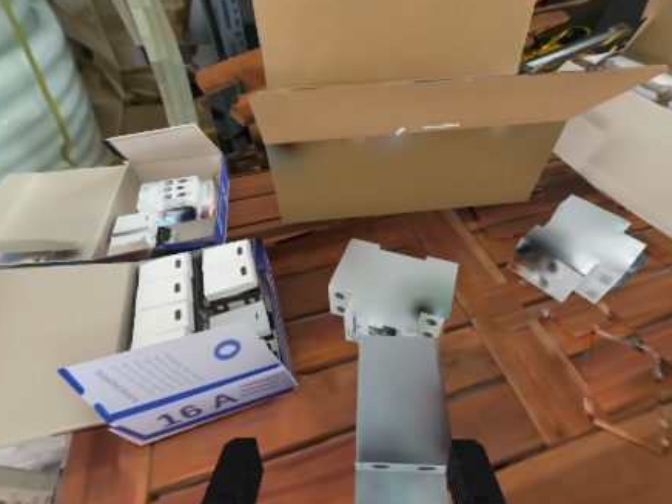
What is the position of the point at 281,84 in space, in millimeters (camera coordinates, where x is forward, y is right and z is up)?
(343, -55, 170)

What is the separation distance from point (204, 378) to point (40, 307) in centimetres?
13.0

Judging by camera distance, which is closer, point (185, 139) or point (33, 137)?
point (185, 139)

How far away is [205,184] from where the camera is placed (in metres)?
0.38

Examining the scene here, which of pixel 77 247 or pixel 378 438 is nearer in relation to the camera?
pixel 378 438

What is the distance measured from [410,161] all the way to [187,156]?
24.4 centimetres

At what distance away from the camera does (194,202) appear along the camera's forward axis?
0.35 m

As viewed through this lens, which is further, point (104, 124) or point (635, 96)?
point (104, 124)

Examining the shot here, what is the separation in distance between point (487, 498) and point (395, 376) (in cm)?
7.0

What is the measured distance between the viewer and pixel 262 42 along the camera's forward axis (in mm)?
321

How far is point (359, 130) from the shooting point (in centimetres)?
27.1

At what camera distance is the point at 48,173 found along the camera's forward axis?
35.1 cm

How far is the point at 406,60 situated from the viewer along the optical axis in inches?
13.37

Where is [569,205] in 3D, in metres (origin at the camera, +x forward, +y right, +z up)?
(0.299, 0.221, 0.043)

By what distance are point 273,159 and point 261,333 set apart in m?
0.15

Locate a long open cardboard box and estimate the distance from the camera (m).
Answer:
(420,97), 0.216 m

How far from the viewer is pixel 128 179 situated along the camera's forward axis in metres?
0.37

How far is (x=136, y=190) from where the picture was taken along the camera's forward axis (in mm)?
383
